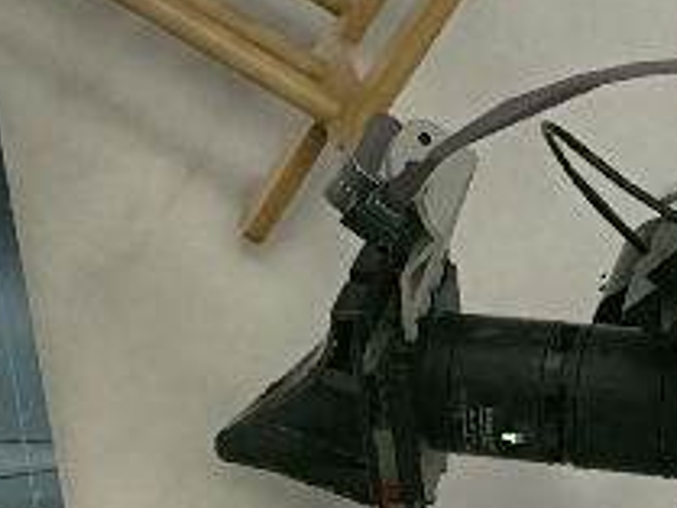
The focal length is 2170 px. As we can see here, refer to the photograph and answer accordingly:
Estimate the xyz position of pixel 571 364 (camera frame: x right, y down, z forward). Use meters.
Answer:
(0.089, 0.042, 0.846)

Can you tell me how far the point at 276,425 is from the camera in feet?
3.018

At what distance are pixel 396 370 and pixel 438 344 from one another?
32 millimetres

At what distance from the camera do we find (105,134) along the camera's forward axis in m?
1.048

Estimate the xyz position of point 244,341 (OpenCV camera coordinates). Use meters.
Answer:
(-0.045, 0.042, 1.045)

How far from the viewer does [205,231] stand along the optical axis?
1.056 m

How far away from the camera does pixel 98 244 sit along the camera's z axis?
102.5 cm

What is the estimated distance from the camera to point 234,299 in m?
1.050

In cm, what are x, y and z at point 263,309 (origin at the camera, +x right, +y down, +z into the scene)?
(-3.6, 2.7, 105.6)

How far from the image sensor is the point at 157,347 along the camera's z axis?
1.021 meters

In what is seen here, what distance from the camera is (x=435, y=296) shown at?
871 mm

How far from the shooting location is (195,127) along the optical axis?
3.522 feet

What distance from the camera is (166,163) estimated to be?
105.8 centimetres
